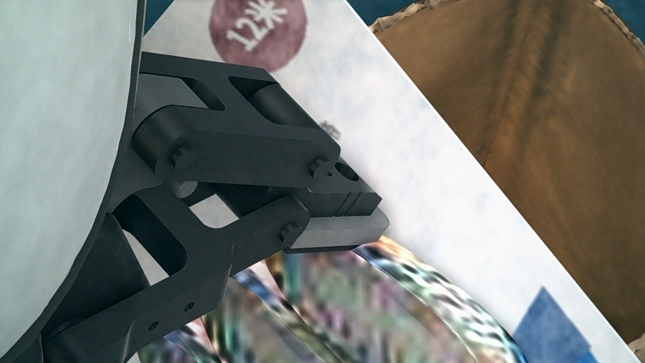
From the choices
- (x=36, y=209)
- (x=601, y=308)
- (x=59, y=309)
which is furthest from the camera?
(x=601, y=308)

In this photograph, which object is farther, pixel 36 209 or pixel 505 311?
pixel 505 311

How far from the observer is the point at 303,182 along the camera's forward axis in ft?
1.47

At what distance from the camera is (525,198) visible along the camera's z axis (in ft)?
2.57

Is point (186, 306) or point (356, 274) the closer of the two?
point (186, 306)

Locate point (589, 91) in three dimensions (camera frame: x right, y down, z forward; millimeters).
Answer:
(85, -29, 702)

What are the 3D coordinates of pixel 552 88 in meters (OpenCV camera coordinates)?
(0.075, -0.030, 0.722)

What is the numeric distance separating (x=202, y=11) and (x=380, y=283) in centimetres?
9.0

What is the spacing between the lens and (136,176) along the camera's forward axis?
0.42 m

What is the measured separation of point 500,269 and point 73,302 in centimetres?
10.9

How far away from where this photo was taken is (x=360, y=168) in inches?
19.96

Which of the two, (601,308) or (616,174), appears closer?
(616,174)

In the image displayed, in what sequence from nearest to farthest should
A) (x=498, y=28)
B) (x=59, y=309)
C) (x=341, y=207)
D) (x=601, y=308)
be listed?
(x=59, y=309), (x=341, y=207), (x=498, y=28), (x=601, y=308)

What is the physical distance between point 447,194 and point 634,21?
371 mm

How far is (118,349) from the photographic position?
0.43m

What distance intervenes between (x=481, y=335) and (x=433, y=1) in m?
0.21

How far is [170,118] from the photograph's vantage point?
40.5 cm

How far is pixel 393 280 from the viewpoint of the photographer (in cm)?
48.3

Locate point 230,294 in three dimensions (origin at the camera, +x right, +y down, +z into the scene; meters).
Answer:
(-0.021, 0.026, 0.507)

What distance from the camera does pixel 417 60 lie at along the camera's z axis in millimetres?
693

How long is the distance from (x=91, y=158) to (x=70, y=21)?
0.02m

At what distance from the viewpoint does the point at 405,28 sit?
2.200ft
